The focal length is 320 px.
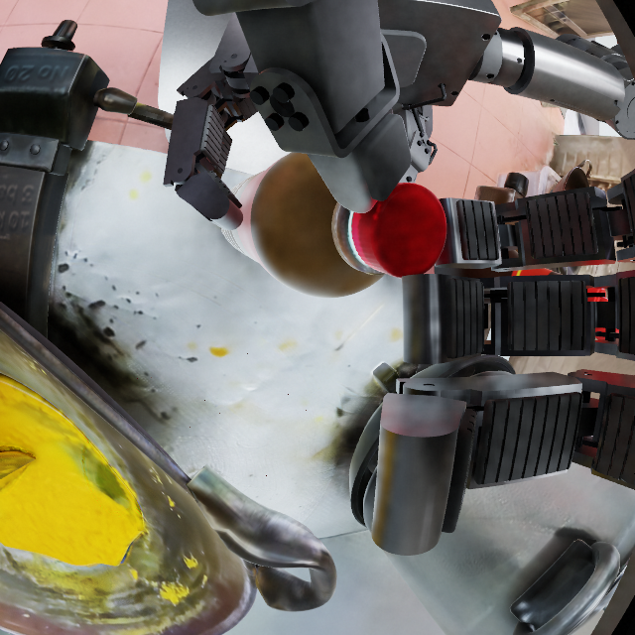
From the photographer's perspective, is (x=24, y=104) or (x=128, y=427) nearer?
(x=128, y=427)

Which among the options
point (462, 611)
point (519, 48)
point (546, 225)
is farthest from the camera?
point (462, 611)

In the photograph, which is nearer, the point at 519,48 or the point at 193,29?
the point at 519,48

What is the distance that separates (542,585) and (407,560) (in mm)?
166

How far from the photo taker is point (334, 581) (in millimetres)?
122

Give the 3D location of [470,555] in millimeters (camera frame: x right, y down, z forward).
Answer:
(138, 213, 209)

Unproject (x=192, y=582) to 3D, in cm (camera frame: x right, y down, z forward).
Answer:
(-12.2, 26.1, 22.1)

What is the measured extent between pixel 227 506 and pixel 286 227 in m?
0.12

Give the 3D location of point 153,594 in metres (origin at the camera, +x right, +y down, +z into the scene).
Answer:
(-0.184, 0.311, 0.228)

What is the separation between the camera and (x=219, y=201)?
0.13 metres

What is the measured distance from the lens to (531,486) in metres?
0.21

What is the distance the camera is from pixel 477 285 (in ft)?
0.27

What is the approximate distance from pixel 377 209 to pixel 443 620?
1.249ft

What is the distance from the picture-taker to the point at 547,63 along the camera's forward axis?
0.366ft

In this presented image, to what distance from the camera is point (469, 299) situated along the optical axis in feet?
0.26

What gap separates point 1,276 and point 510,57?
0.42 meters

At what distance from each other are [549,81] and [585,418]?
19.4 cm

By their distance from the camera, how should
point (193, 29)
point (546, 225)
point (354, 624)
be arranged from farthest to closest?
point (354, 624)
point (193, 29)
point (546, 225)

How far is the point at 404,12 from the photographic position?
9.9 centimetres

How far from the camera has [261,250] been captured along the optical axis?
133mm

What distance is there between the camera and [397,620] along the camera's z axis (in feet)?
1.30

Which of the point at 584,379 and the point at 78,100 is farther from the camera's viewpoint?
the point at 78,100
